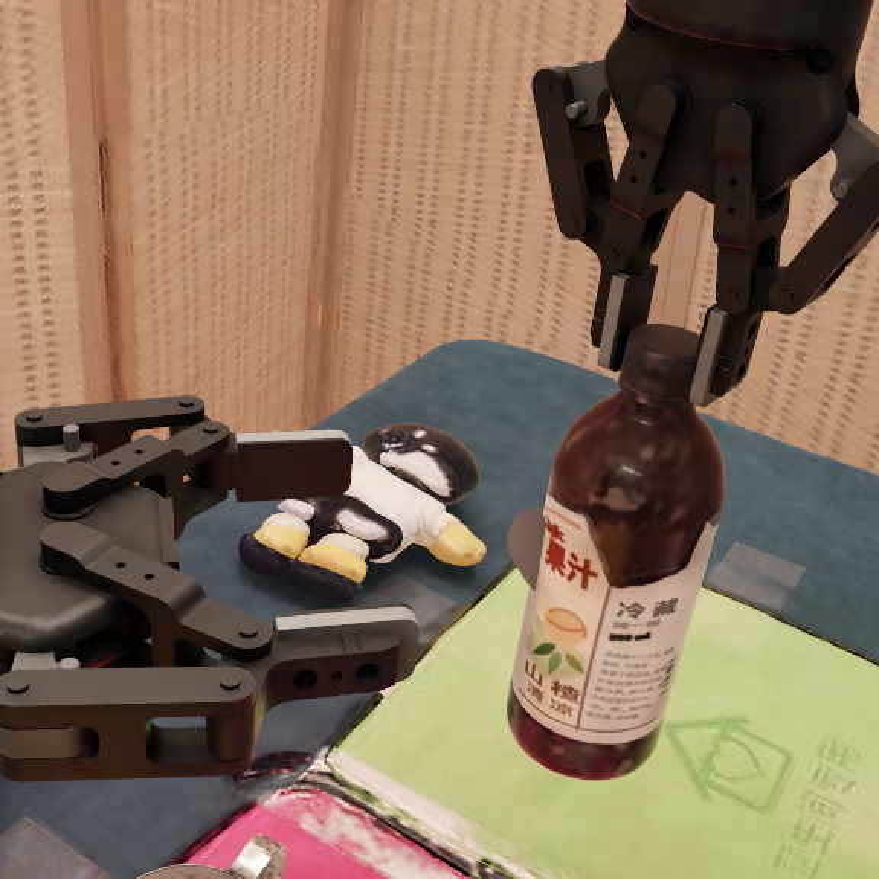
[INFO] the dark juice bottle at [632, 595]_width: 7.3 centimeters.
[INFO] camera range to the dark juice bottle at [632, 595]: 44.0 centimeters.
